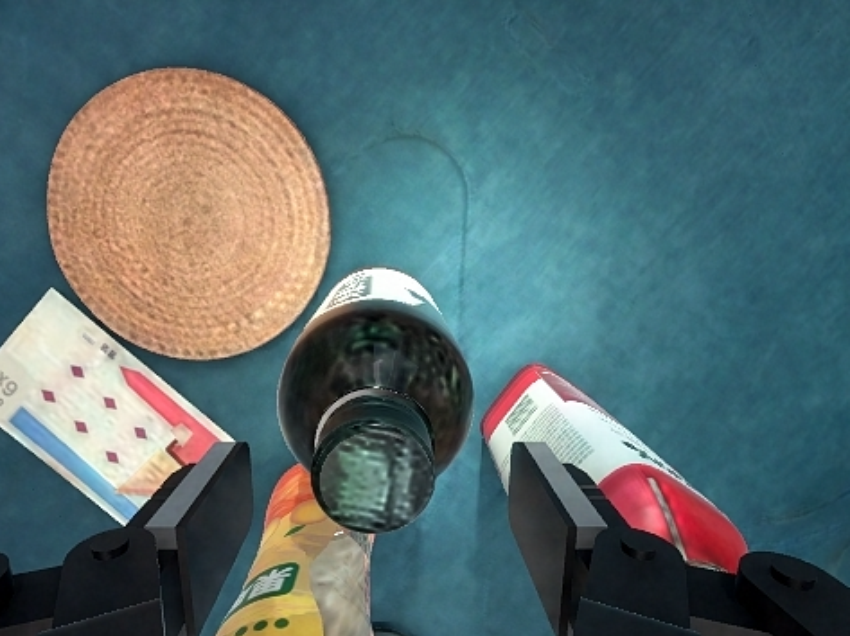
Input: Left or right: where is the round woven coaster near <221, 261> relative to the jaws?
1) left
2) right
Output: 1)
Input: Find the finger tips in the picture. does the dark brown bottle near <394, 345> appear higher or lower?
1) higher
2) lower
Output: 1)
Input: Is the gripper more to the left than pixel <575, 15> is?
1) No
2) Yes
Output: 2)
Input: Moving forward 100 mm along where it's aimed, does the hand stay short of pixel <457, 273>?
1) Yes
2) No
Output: 1)
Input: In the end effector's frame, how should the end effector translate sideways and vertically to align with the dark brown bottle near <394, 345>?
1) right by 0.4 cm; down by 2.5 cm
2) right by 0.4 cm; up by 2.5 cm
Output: 2)
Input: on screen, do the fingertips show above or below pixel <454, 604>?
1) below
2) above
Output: 2)
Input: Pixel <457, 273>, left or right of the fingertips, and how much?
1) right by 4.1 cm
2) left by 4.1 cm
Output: 1)
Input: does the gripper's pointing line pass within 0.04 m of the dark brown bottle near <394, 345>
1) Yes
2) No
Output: 1)
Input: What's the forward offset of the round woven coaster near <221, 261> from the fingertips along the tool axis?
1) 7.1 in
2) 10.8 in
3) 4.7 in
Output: 1)
